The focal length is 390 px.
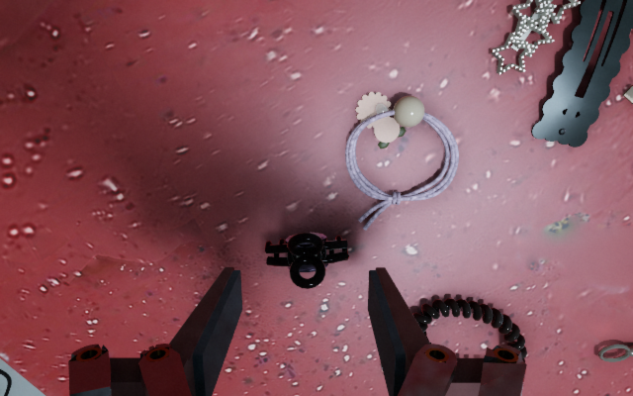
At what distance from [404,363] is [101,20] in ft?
0.628

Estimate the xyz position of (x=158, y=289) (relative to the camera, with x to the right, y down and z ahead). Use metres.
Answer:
(-0.086, 0.050, 0.213)

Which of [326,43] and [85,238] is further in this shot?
[85,238]

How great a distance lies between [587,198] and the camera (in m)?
0.201

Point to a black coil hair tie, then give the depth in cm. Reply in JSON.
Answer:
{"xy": [507, 335], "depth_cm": 21.1}

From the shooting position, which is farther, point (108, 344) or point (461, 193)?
point (108, 344)

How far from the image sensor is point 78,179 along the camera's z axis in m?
0.198

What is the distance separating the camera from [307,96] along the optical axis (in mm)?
188

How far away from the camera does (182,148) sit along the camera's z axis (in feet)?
0.637

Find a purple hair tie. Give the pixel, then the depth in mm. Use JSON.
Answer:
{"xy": [408, 113], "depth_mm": 176}

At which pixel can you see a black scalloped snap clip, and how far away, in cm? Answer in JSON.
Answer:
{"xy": [564, 85], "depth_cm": 18.2}

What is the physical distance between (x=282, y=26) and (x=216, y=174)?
0.078m

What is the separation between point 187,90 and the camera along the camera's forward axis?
0.187m

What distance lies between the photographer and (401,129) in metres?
0.191

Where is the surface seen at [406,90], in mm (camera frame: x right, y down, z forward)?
(43, -52, 187)

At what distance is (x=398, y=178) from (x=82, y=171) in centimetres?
16.0

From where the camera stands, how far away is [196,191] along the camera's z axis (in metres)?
0.200

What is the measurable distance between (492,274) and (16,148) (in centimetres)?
25.4

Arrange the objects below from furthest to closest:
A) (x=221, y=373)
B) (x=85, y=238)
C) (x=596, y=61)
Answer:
(x=221, y=373), (x=85, y=238), (x=596, y=61)

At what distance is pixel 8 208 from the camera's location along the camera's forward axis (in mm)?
202

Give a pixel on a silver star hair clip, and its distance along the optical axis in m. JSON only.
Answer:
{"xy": [544, 15], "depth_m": 0.174}
